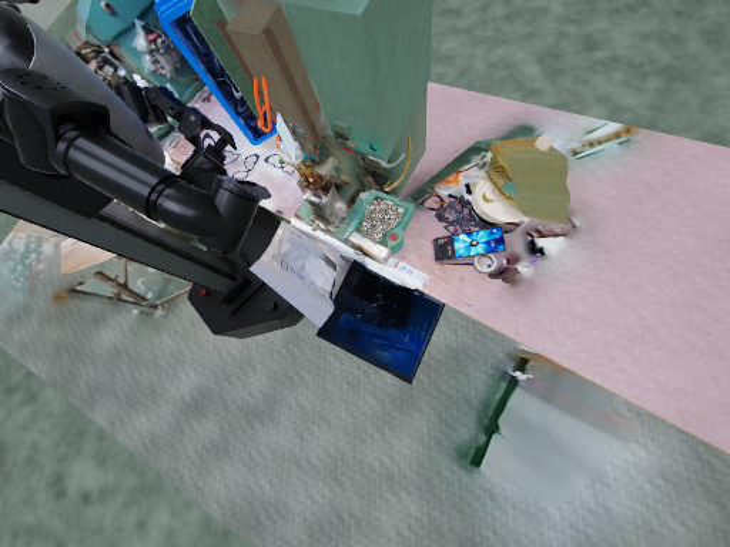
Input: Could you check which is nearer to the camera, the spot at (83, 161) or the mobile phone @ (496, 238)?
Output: the spot at (83, 161)
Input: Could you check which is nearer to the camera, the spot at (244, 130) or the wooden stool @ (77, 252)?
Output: the spot at (244, 130)
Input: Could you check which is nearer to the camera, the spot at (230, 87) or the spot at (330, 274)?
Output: the spot at (230, 87)
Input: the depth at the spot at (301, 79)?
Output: Its depth is about 22.9 inches.
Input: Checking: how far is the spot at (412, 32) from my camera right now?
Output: It's about 22.4 inches away.
